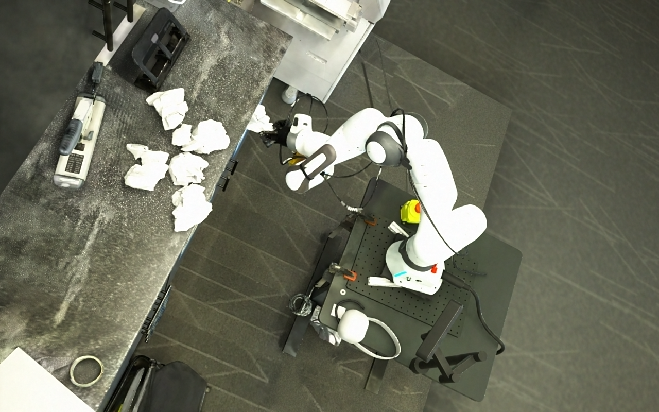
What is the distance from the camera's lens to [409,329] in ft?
6.543

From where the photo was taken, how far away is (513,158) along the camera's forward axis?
3.393 meters

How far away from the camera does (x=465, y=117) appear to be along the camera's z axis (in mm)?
3367

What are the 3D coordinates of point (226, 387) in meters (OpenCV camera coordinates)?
(-0.454, 0.796, 2.527)

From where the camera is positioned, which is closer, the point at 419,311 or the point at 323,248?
the point at 419,311

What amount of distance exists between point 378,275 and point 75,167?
1041 millimetres

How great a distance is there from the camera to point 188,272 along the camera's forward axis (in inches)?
103.48

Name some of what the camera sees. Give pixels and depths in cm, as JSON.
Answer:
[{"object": "printer tray", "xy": [301, 19], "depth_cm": 213.0}, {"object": "black hole punch", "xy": [161, 46], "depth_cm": 188.3}, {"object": "heavy duty stapler", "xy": [77, 158], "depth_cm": 175.2}, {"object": "white tissue", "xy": [173, 110], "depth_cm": 184.9}]

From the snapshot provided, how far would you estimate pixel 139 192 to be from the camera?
180.3cm

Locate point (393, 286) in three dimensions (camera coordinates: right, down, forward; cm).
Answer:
(22.2, 28.2, 201.0)

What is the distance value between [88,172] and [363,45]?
6.479 ft

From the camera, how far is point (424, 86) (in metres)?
3.347

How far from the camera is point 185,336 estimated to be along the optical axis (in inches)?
100.00

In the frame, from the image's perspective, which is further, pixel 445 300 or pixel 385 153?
pixel 445 300

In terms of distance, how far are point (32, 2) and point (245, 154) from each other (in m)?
2.051

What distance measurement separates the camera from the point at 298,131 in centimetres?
194.8

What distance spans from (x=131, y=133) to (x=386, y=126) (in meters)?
0.831

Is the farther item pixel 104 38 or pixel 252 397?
pixel 252 397
